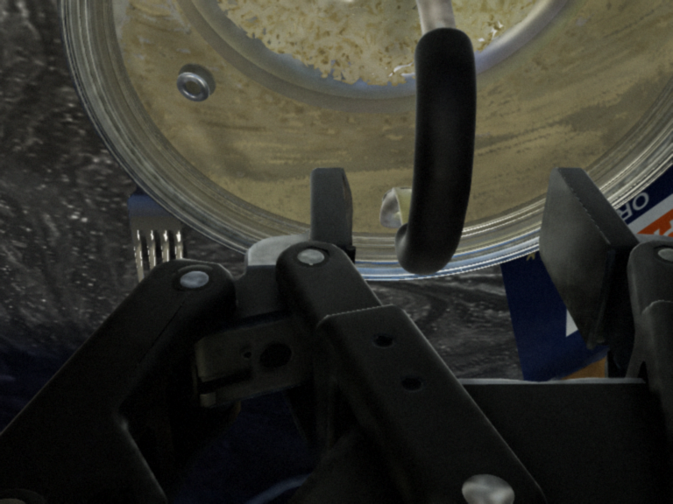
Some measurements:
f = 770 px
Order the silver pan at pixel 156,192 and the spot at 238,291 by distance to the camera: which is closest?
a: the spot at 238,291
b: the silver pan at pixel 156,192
a: the spot at 238,291
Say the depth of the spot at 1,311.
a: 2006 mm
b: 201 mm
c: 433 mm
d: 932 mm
c: 433 mm
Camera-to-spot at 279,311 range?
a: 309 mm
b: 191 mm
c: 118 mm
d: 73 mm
c: 118 mm
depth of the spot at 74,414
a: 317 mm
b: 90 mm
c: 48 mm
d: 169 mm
b: 90 mm
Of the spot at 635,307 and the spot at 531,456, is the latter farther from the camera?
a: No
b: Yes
a: No
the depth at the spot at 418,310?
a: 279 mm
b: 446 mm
b: 446 mm
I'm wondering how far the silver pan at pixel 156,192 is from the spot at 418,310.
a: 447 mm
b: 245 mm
b: 245 mm
